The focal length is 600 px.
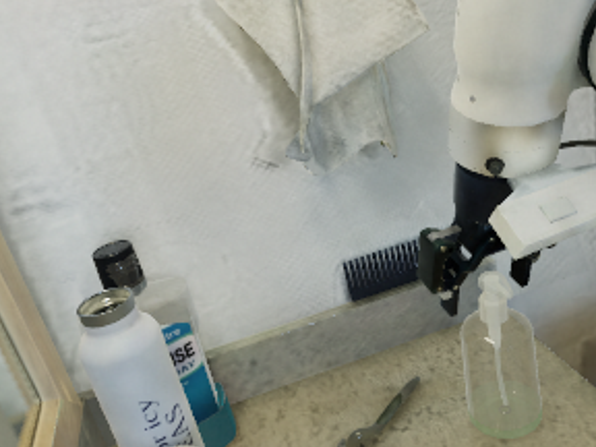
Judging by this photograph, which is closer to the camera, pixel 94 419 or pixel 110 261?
pixel 110 261

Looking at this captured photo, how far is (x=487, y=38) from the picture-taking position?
0.398m

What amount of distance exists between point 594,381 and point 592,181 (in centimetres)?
63.3

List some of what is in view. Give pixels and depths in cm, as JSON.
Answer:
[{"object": "tall white metal container", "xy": [127, 398], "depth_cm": 53.9}, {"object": "pump bottle", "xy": [487, 390], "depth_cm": 59.6}, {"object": "black comb", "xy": [406, 276], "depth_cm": 77.9}, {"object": "hanging off-white towel", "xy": [350, 1], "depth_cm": 55.7}, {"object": "grey razor", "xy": [346, 445], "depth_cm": 64.1}]

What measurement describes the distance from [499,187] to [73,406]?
503 mm

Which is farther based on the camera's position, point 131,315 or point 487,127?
point 131,315

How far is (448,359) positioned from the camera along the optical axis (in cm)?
75.1

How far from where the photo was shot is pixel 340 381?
759 millimetres

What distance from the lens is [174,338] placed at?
625 mm

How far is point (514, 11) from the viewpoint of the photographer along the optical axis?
0.379m

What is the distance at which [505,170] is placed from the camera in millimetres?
452

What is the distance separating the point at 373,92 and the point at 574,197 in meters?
0.248

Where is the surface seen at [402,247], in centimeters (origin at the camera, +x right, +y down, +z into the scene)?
(13.7, 3.1, 77.0)

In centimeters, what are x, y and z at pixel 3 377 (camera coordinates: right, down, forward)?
(-26.0, 13.6, 54.2)

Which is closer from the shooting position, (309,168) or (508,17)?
(508,17)

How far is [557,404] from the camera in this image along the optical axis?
64.1 centimetres

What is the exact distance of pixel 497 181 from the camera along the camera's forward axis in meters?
0.470

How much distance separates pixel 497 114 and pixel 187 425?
40.4cm
